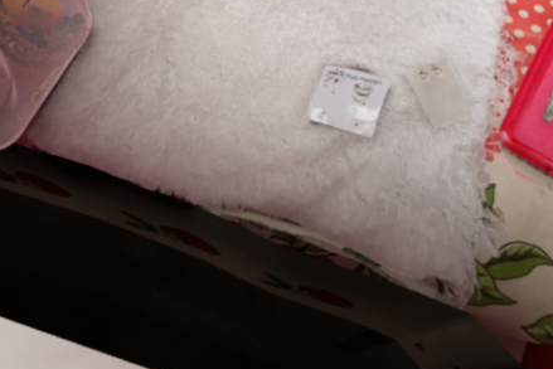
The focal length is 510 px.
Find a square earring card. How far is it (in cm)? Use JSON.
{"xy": [349, 103], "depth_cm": 29.3}
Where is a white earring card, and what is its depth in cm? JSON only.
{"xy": [435, 100], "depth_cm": 29.5}
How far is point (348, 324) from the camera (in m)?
0.821
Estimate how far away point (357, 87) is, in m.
0.292
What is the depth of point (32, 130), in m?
0.282
